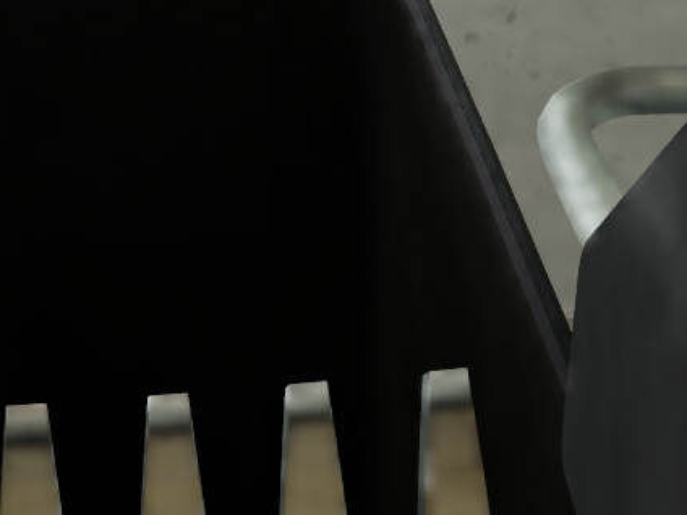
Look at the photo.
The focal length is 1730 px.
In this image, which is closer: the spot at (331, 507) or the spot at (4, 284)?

The spot at (331, 507).

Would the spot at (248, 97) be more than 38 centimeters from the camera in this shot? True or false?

False.

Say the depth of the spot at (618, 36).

39.4 centimeters.

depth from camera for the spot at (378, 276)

16.0 centimeters.

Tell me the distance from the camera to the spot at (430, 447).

7.1 centimeters.

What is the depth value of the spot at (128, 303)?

16.8 centimeters.

